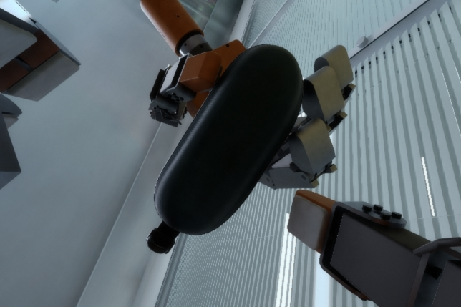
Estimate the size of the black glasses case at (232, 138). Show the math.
Actual size ≈ 17.4 cm
Edge pixels: (157, 253), (290, 52)
Apparent size = √((290 − 157)² + (253 − 52)²) = 241 px
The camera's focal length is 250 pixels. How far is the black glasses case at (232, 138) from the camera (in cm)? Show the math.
Distance from the camera = focal length × actual size / apparent size = 250 × 17.4 / 241 = 18.0 cm
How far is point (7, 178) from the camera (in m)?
0.02
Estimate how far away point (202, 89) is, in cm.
20.9
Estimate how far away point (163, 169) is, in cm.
20.1
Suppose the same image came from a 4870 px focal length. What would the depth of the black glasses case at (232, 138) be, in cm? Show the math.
Distance from the camera = focal length × actual size / apparent size = 4870 × 17.4 / 241 = 351.6 cm
